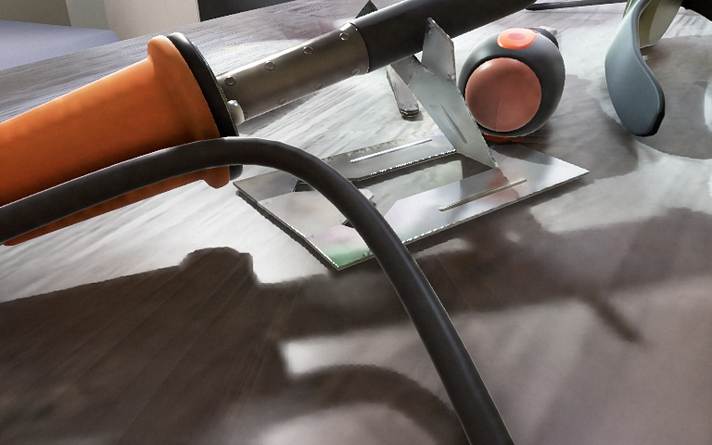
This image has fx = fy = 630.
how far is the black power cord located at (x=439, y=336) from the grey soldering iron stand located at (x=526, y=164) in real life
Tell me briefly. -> Just about 96 mm.
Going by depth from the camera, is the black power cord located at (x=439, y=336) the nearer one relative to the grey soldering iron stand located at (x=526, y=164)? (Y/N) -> Y
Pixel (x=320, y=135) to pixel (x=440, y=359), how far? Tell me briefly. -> They're about 128 mm apart.
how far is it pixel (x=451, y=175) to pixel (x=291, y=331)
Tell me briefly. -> I'd say 77 mm.
